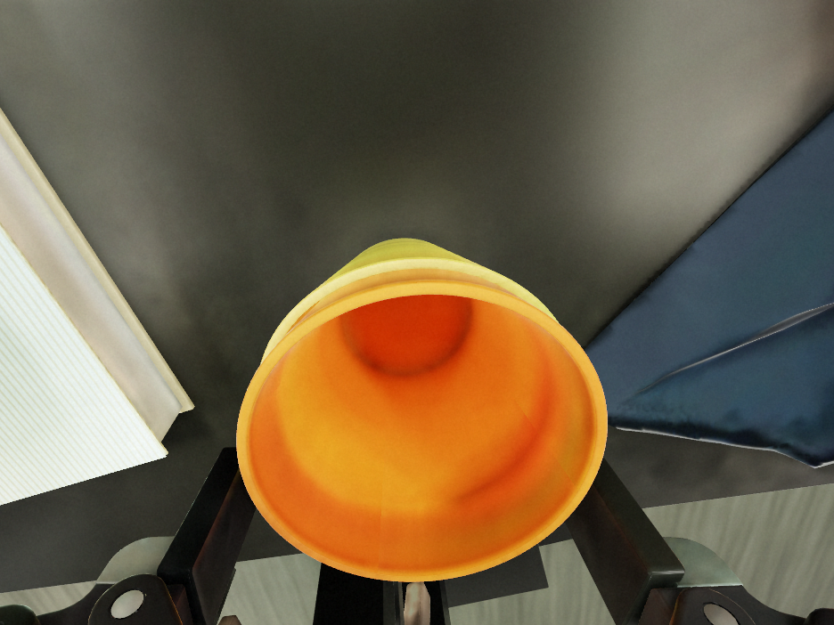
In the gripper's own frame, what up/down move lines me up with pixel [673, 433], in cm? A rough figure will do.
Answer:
5 down
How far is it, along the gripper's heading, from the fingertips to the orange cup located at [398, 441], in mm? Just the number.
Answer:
9
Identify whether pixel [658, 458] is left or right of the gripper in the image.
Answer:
right
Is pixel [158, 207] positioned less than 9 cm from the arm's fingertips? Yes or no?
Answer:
no
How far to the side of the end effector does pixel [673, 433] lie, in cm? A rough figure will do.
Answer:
14 right
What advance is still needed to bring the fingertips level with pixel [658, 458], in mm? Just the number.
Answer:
67
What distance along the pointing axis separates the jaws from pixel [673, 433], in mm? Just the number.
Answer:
65
